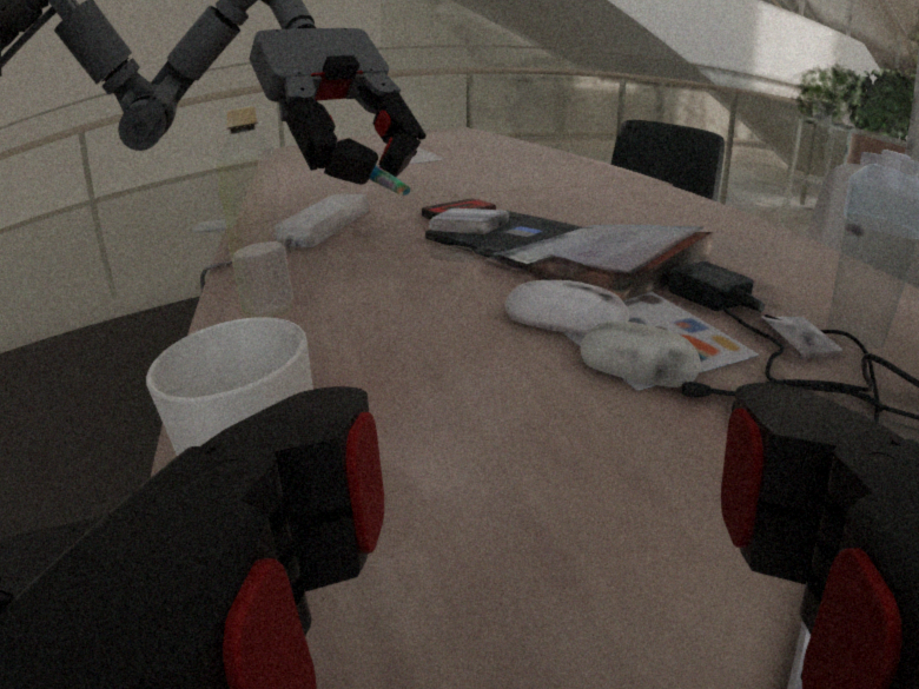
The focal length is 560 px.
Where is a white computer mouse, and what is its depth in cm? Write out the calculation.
Position in the image: (583, 300)
Edges: (507, 295), (629, 317)
Span in pixels = sqrt((629 - 507)^2 + (317 - 295)^2) = 124 px
True span: about 11.9 cm
Depth = focal length * true span / span in pixels = 560 * 11.9 / 124 = 53.7 cm
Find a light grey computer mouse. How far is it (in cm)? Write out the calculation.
Position in the image: (637, 348)
Edges: (583, 338), (699, 367)
Span in pixels = sqrt((699 - 583)^2 + (367 - 338)^2) = 120 px
True span: about 10.0 cm
Depth = focal length * true span / span in pixels = 560 * 10.0 / 120 = 46.7 cm
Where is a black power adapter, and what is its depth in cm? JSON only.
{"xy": [720, 285], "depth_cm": 57.9}
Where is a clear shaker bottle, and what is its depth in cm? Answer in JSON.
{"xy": [864, 298], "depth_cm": 49.7}
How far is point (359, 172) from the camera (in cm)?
59.9
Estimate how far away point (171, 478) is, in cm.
9.4
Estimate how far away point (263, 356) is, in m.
0.295
